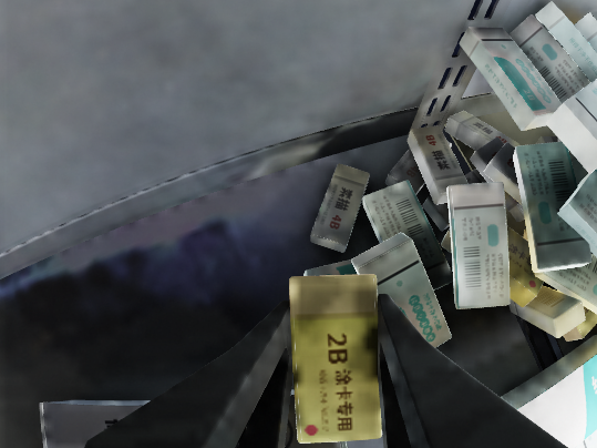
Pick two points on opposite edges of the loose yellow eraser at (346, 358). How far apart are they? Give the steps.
Physical size: about 2.5 cm
Edges: (292, 360), (377, 357)
Apparent size = sqrt((377 - 292)^2 + (360 - 357)^2) = 85 px
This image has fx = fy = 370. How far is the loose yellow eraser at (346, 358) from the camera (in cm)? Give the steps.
Depth = focal length * physical size / apparent size = 370 * 2.5 / 85 = 10.9 cm
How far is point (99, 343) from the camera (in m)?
0.149
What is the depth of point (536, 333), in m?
0.188
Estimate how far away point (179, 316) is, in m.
0.161
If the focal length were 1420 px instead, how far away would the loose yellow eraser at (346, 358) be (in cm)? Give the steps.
Depth = focal length * physical size / apparent size = 1420 * 2.5 / 85 = 41.8 cm
